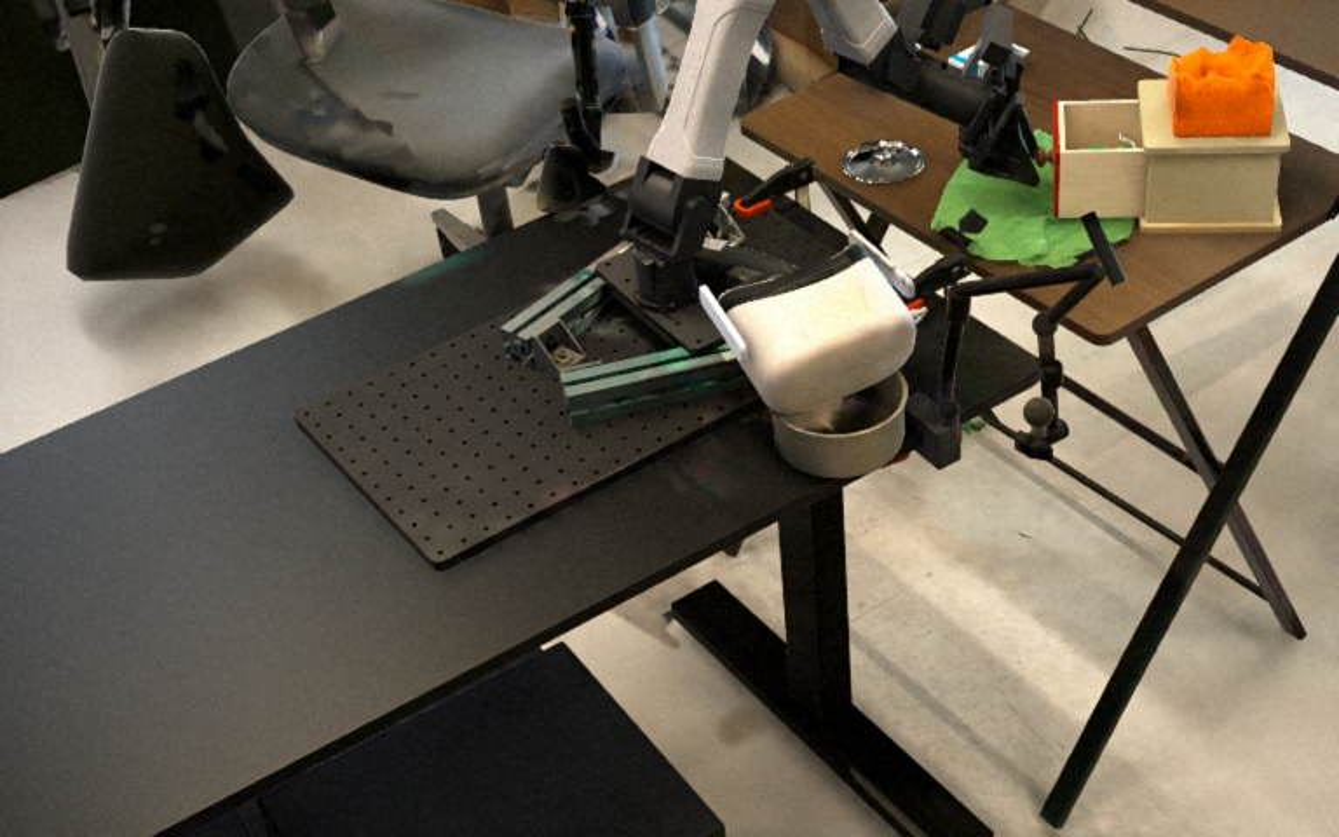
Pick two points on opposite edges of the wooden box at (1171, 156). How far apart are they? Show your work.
Real size ~ 26.5 cm
Opposite edges: (1035, 156), (1281, 156)
Size in pixels = 1281 - 1035 = 246 px
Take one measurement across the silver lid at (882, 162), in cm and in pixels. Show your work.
Real size ~ 9.9 cm
Opposite edges: (842, 162), (925, 162)
Size in pixels = 925 - 842 = 83 px
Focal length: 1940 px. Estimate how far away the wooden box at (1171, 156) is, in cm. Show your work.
Distance = focal length * real size / size in pixels = 1940 * 26.5 / 246 = 209.0 cm
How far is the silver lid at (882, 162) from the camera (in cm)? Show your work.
Distance = focal length * real size / size in pixels = 1940 * 9.9 / 83 = 231.4 cm
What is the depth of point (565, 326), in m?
2.02
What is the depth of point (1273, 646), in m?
2.60
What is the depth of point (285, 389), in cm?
205.5
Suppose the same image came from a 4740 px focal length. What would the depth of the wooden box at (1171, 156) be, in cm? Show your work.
Distance = focal length * real size / size in pixels = 4740 * 26.5 / 246 = 510.6 cm
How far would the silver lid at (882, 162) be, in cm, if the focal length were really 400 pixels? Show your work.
Distance = focal length * real size / size in pixels = 400 * 9.9 / 83 = 47.7 cm
